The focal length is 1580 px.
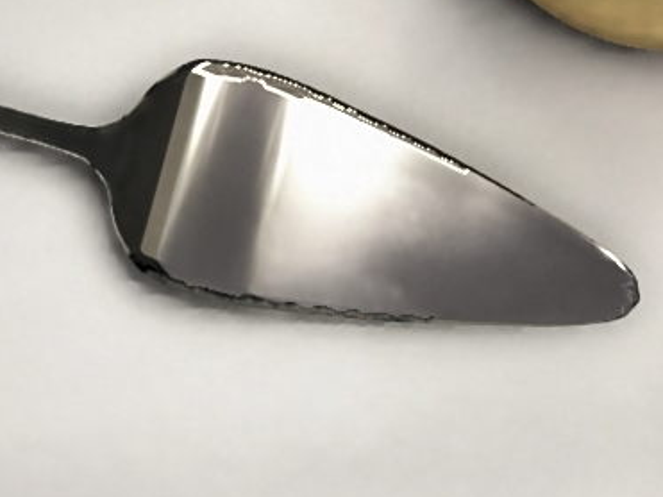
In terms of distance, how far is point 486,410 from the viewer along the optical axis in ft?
1.07

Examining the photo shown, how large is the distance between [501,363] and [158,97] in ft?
0.29

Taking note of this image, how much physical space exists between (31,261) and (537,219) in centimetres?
10.5

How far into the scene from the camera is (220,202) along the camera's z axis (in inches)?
12.47

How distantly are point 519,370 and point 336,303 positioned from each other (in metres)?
0.04

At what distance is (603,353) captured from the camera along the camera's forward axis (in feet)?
1.08

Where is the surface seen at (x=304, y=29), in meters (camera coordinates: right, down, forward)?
(-0.006, -0.047, 0.337)

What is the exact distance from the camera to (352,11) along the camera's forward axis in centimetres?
33.8

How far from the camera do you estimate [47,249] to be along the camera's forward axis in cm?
32.6

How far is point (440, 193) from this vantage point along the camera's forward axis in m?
0.32

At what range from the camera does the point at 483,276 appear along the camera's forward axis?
12.79 inches

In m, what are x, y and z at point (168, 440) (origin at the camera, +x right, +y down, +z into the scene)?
(-0.033, 0.039, 0.321)

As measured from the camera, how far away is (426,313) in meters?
0.32

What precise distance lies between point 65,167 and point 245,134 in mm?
41

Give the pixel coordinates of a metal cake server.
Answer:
(236, 193)
